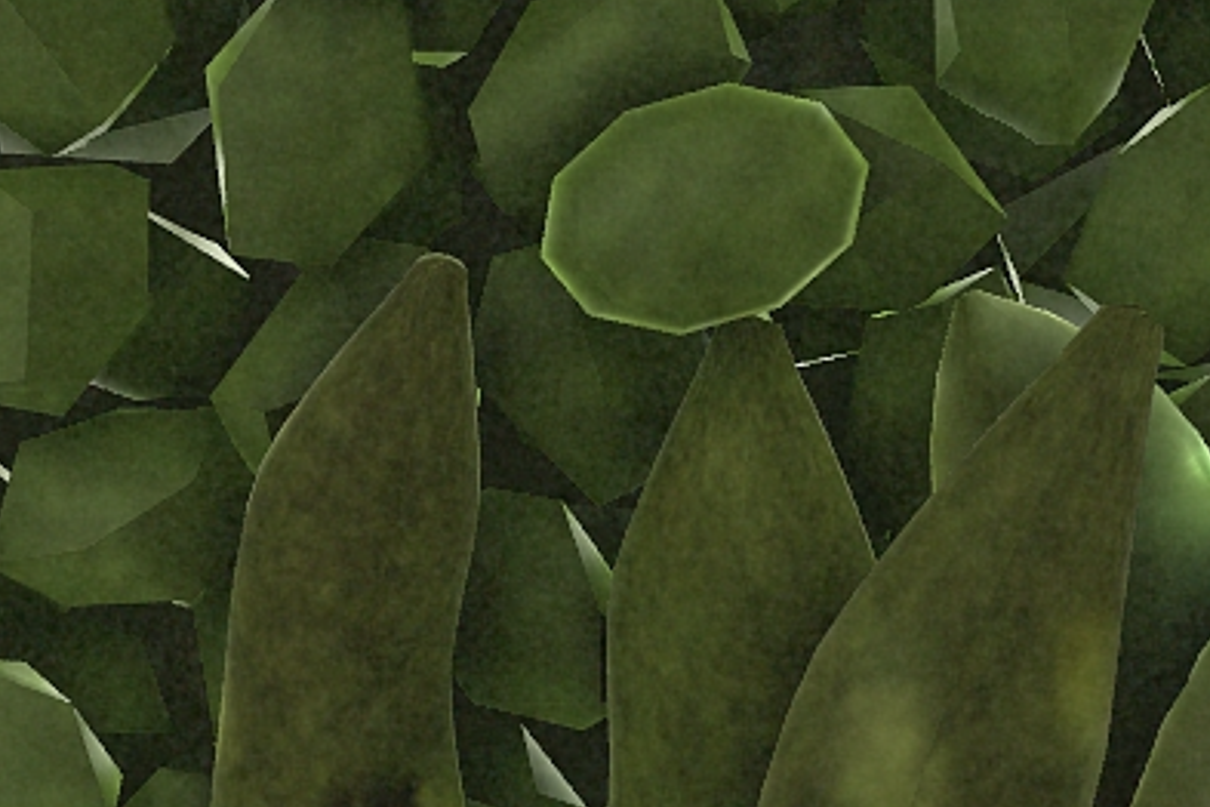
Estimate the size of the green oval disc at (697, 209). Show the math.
Physical size ≈ 1.4 cm
Opposite edges: (542, 253), (868, 163)
Size in pixels = √((868 - 542)² + (253 - 163)²) = 338 px
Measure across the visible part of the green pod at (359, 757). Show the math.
Physical size ≈ 1.0 cm
Opposite edges: (215, 765), (455, 752)
Size in pixels = √((455 - 215)² + (765 - 752)²) = 240 px
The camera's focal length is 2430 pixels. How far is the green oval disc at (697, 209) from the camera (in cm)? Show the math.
Distance = focal length · physical size / size in pixels = 2430 · 1.4 / 338 = 10.1 cm
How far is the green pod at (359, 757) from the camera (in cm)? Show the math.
Distance = focal length · physical size / size in pixels = 2430 · 1.0 / 240 = 10.1 cm
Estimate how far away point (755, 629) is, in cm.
9.9
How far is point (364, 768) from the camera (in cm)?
10.3
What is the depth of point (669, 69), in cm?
10.1
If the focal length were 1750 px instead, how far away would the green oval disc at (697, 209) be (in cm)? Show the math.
Distance = focal length · physical size / size in pixels = 1750 · 1.4 / 338 = 7.2 cm
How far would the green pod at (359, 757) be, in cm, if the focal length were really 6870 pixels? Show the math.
Distance = focal length · physical size / size in pixels = 6870 · 1.0 / 240 = 28.6 cm
